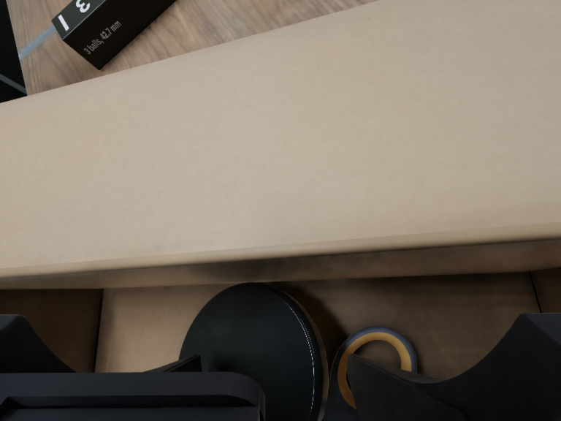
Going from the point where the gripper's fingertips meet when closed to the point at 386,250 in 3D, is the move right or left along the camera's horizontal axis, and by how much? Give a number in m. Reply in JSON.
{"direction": "right", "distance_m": 0.028}

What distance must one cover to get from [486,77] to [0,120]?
0.22m

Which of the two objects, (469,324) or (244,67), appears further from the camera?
(469,324)

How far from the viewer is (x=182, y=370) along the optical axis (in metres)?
0.12

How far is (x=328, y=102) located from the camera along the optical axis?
9.4 centimetres

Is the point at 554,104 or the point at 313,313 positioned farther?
the point at 313,313

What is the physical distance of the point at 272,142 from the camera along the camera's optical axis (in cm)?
9.2

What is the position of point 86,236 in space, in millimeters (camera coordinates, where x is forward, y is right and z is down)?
(96, -64, 9)

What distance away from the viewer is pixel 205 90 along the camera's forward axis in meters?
0.12

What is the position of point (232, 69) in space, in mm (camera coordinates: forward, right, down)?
(119, -20, -58)

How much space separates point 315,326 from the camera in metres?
0.15

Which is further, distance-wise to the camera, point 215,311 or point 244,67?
point 215,311

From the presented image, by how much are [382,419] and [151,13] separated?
40.9cm

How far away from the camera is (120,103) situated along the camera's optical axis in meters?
0.13

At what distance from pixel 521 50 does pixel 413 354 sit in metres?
0.14

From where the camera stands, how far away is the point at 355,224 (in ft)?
0.24

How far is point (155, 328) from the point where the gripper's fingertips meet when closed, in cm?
11.7

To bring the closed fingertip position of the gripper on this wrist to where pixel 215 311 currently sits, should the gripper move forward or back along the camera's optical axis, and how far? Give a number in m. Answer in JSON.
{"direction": "forward", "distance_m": 0.020}

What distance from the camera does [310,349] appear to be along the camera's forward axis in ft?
0.44

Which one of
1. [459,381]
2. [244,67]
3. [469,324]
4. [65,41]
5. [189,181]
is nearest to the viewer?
[459,381]

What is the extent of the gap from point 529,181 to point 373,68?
2.24 inches

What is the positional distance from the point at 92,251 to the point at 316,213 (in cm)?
7.3

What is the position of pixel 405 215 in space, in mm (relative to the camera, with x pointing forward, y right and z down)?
(70, 30, 1)

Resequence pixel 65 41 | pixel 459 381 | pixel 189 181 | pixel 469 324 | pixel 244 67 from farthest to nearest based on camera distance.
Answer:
1. pixel 65 41
2. pixel 469 324
3. pixel 244 67
4. pixel 189 181
5. pixel 459 381

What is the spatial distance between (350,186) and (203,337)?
0.13 meters

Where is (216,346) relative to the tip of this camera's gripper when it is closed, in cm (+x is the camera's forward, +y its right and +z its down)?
(1.1, -3.2, -0.2)

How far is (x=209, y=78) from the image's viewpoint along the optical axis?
120 mm
